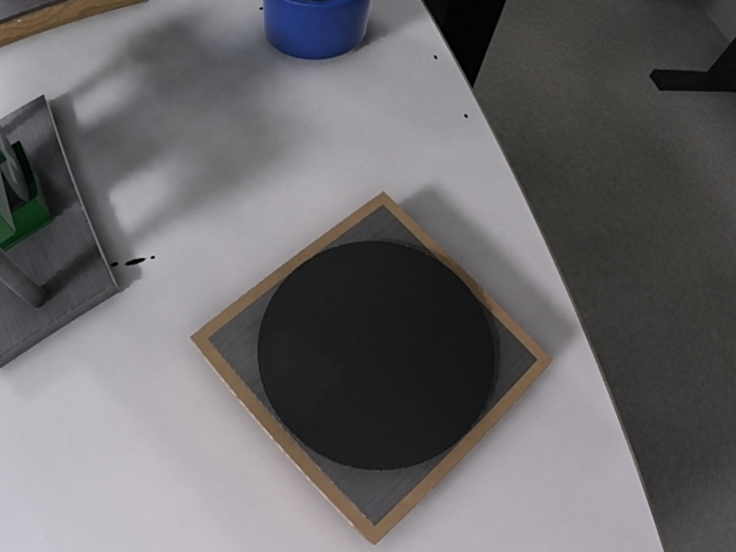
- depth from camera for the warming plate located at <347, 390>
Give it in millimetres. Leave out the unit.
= 179
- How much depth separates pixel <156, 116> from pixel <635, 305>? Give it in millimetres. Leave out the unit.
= 834
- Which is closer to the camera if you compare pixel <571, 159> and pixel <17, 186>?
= pixel <17, 186>
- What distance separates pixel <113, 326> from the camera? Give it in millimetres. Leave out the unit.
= 205
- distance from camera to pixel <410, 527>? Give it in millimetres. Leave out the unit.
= 185
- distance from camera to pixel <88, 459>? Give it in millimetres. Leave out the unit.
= 181
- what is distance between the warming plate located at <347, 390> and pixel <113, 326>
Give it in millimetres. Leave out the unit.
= 108
